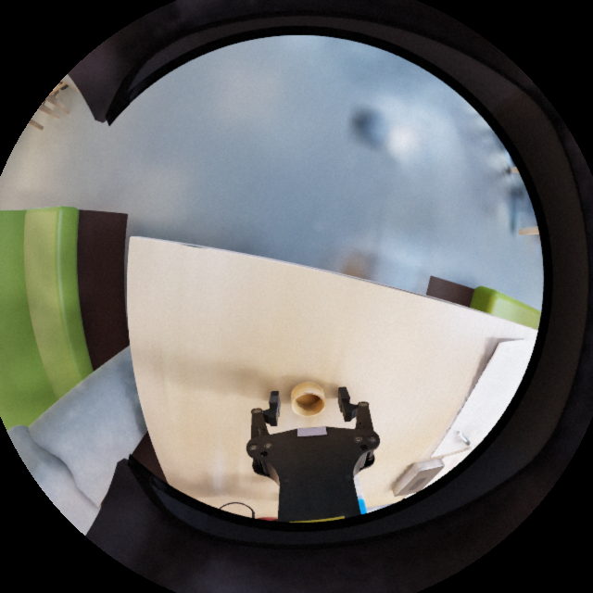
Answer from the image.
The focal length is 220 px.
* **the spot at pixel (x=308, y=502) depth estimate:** 3.1 in.
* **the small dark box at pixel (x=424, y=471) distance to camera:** 8.6 in.
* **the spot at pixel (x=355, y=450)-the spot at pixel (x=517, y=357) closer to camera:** The spot at pixel (x=355, y=450).
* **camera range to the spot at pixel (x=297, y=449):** 4.7 in.
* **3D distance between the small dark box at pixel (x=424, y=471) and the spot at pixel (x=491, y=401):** 5.7 in.
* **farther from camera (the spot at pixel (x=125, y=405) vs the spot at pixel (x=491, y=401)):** The spot at pixel (x=125, y=405).
